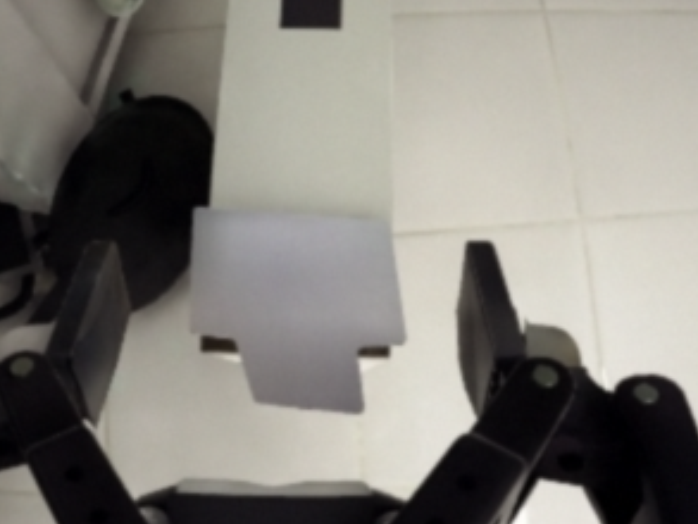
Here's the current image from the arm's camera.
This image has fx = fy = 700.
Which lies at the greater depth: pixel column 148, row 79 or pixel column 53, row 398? Pixel column 148, row 79
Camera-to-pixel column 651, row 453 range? 106 millimeters
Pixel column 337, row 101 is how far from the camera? 148 millimeters
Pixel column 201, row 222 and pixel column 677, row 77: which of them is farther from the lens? Pixel column 677, row 77
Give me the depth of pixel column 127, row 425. 296 millimeters
